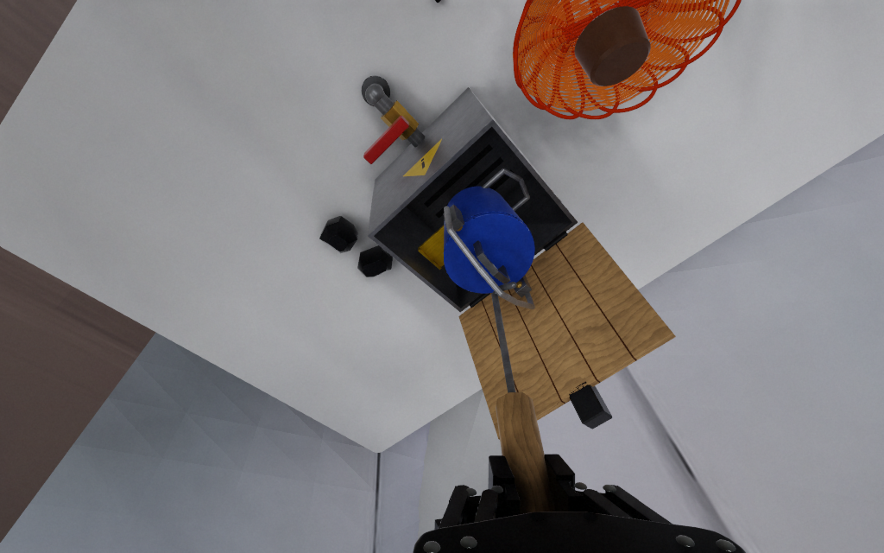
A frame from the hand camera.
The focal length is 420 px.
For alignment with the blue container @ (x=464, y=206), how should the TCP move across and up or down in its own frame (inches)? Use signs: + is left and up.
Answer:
[+0.6, +5.3]
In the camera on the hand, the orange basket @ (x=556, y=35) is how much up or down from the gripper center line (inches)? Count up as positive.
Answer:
+11.5
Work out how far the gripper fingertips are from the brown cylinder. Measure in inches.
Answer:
12.5
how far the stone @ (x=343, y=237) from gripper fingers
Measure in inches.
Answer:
12.3
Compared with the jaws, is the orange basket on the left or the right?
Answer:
right
